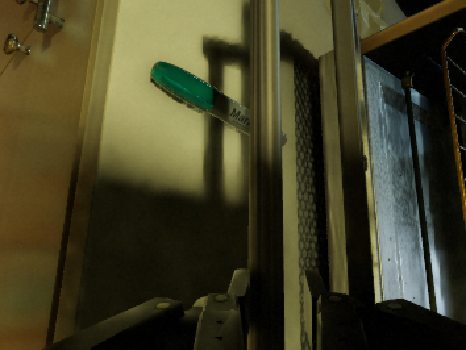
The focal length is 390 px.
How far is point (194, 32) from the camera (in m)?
0.333
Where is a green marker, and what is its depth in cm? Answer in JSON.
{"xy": [195, 96], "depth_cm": 29.4}
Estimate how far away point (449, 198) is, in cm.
47.8
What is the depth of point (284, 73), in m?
0.411
